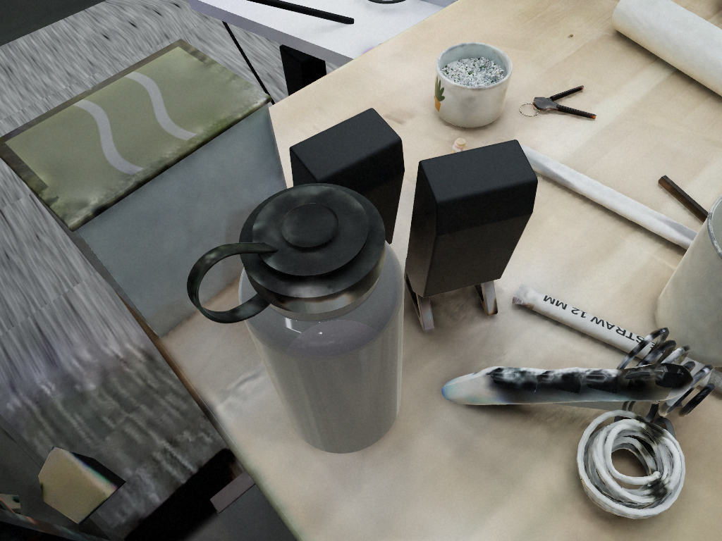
**how far the black speaker seen at <465, 208> from the white rod seen at <651, 217>**
about 26.1 cm

**how far the point at <42, 334> from the white plant pot seen at <460, 70>**
about 151.1 cm

**how far the box seen at <148, 138> from the wrapped straw seen at <561, 310>**
about 34.8 cm

**how far the point at <46, 275> from the point at <529, 260>**
about 167.6 cm

**how far the point at <493, 233> from the point at <253, 180>**
about 19.8 cm

